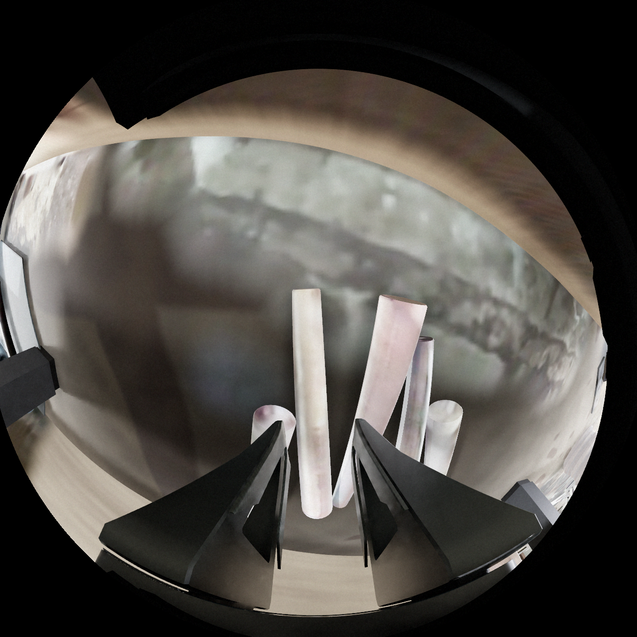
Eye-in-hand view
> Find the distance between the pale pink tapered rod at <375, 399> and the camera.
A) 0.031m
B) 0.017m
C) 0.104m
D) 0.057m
C)
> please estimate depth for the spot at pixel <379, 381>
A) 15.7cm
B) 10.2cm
B)
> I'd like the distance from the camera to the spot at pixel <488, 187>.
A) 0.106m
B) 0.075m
B)
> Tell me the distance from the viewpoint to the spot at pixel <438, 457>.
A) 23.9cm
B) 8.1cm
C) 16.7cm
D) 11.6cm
D)
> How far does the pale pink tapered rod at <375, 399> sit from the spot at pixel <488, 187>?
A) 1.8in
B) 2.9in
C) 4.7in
C)
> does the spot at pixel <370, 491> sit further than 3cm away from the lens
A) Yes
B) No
A)
